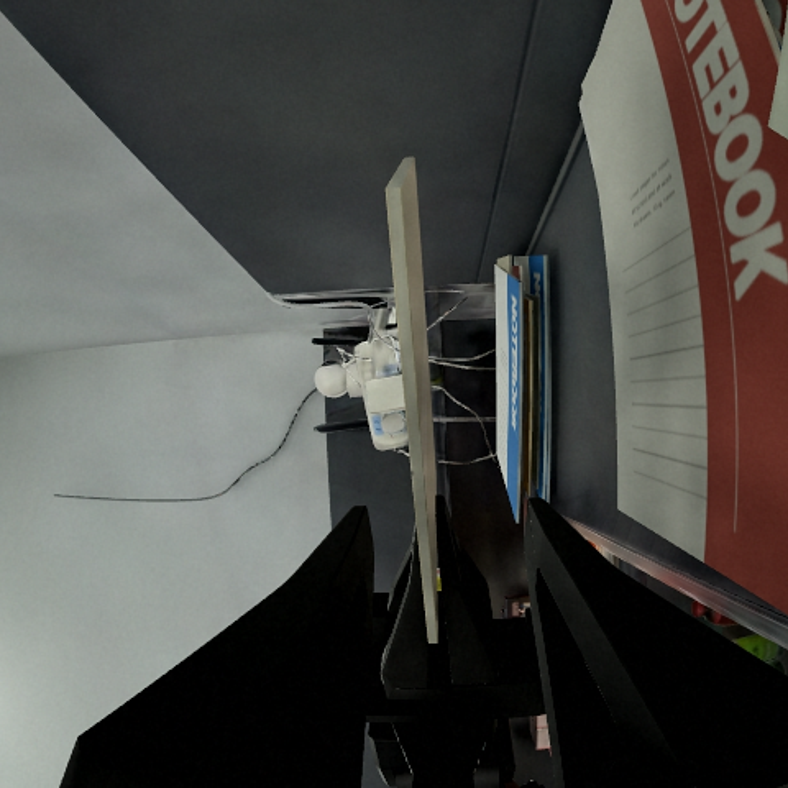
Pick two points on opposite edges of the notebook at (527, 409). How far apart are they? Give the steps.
Actual size: about 19.8 cm
Edges: (527, 299), (527, 495)
Size in the image = 495 - 299 = 196 px
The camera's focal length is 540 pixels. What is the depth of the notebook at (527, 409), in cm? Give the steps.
Distance = focal length * actual size / size in the image = 540 * 19.8 / 196 = 54.6 cm
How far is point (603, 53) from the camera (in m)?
0.230
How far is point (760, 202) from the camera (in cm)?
12.6
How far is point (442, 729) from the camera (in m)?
0.209
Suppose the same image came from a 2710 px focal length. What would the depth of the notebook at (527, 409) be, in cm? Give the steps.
Distance = focal length * actual size / size in the image = 2710 * 19.8 / 196 = 273.8 cm
